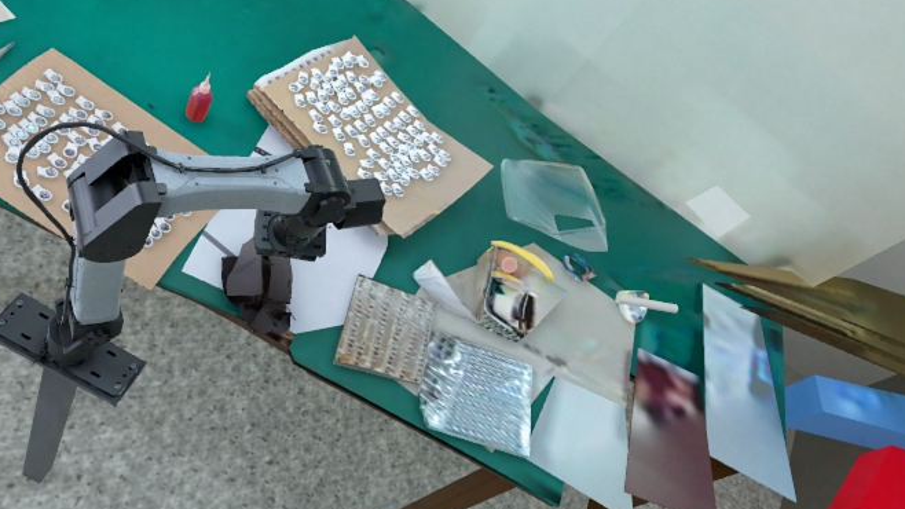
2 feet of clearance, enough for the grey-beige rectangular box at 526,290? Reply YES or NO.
YES
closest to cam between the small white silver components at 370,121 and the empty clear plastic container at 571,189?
The small white silver components.
